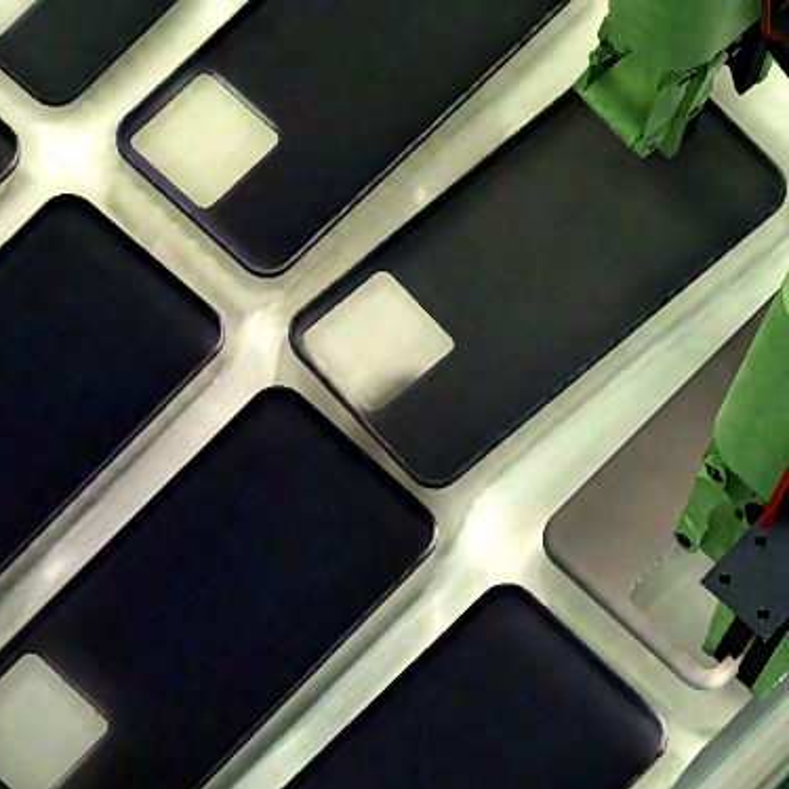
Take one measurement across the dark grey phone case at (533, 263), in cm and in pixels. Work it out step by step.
Real size ≈ 17.0 cm
Opposite edges: (353, 416), (720, 107)
Size in pixels = sqrt((720 - 353)^2 + (416 - 107)^2) = 480 px
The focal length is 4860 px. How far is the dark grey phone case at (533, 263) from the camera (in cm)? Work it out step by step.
Depth = focal length * real size / size in pixels = 4860 * 17.0 / 480 = 172.1 cm
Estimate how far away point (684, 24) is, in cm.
150.9
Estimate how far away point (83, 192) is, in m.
1.69
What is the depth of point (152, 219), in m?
1.68
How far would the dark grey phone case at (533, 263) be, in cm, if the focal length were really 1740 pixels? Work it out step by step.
Depth = focal length * real size / size in pixels = 1740 * 17.0 / 480 = 61.6 cm
